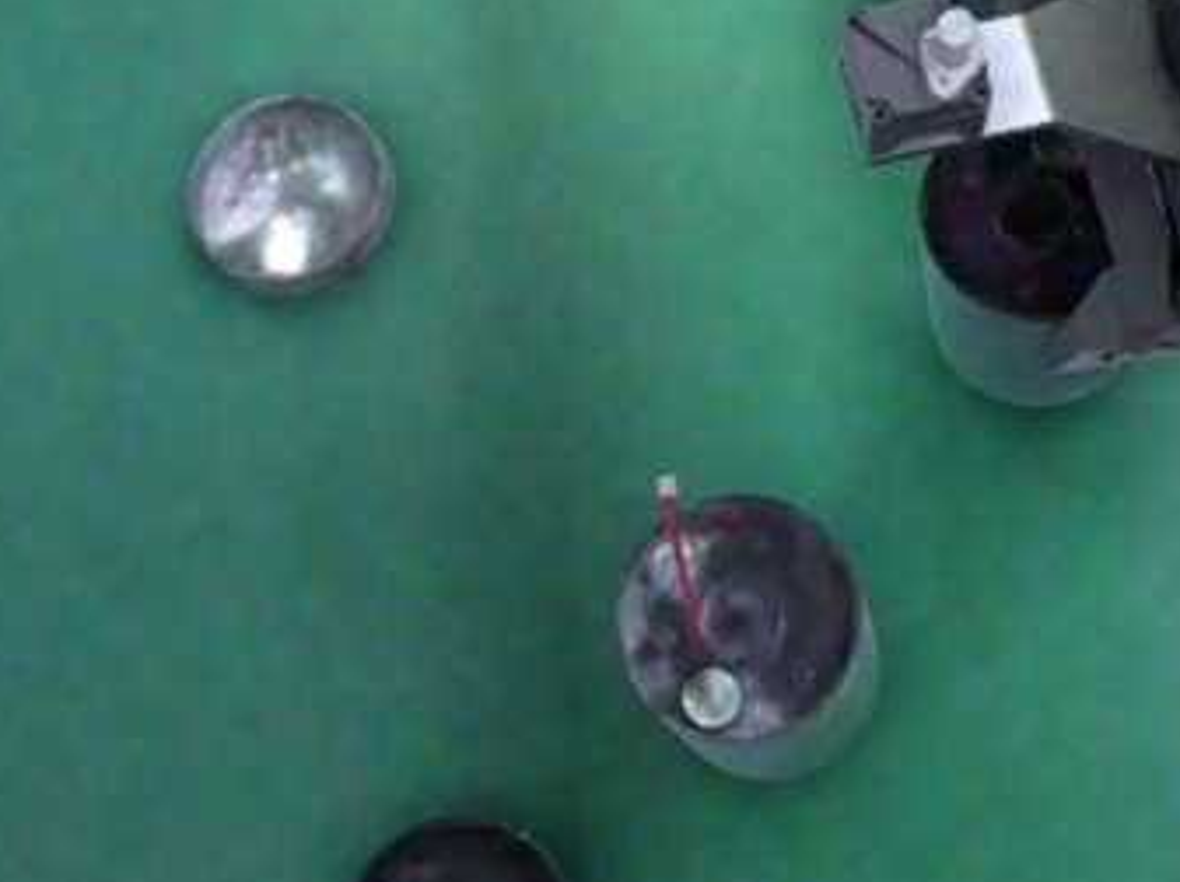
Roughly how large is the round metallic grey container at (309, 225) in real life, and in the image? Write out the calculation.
Physical span ≈ 5.9 cm
Opposite edges: (210, 256), (374, 133)
Apparent span = sqrt((374 - 210)^2 + (256 - 133)^2) = 205 px
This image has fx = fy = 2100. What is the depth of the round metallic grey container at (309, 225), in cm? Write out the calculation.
Depth = focal length * physical span / apparent span = 2100 * 5.9 / 205 = 60.4 cm
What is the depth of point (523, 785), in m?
0.564
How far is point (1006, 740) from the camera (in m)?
0.559
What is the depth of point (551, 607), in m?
0.582
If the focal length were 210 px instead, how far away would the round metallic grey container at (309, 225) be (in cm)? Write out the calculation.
Depth = focal length * physical span / apparent span = 210 * 5.9 / 205 = 6.0 cm
